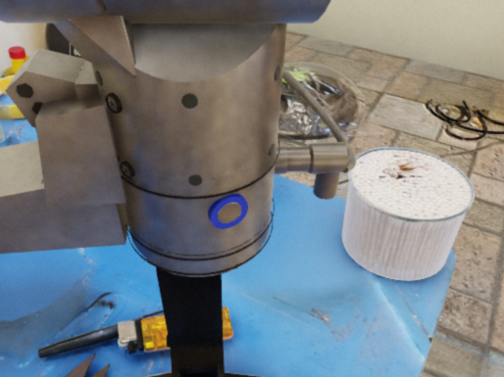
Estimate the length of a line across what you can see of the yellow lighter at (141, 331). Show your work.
True size ≈ 2.2 cm
Opposite edges: (140, 319), (144, 350)
Size in pixels = √((144 − 140)² + (350 − 319)²) = 31 px
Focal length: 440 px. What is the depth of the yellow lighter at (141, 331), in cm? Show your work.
Depth = focal length × true size ÷ size in pixels = 440 × 2.2 ÷ 31 = 31.2 cm
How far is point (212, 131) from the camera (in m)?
0.12
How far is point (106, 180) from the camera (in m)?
0.14
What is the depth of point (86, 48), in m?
0.11
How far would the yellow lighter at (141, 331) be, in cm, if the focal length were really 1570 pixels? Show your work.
Depth = focal length × true size ÷ size in pixels = 1570 × 2.2 ÷ 31 = 111.4 cm
